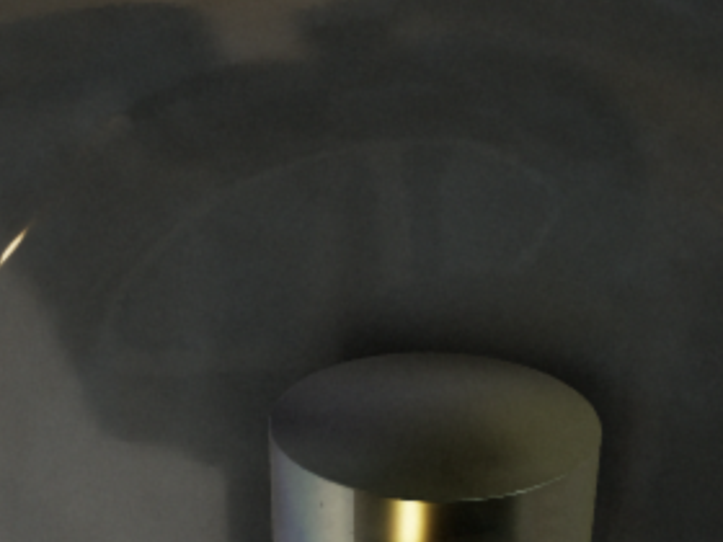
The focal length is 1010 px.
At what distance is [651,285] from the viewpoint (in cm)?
10.0

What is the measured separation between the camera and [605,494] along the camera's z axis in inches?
4.25

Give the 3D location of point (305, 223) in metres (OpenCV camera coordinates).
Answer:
(-0.006, -0.005, 0.110)

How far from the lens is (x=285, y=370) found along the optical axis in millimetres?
116

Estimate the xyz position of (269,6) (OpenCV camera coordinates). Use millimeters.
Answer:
(-8, -24, 97)

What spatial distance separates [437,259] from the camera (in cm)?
10.6

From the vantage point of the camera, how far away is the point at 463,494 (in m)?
0.080

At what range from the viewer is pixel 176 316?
0.390 feet

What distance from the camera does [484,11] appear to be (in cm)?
9.2

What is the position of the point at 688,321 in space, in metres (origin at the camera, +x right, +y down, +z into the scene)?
(0.033, 0.005, 0.099)

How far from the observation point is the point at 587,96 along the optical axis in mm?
95

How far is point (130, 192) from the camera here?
4.50 inches
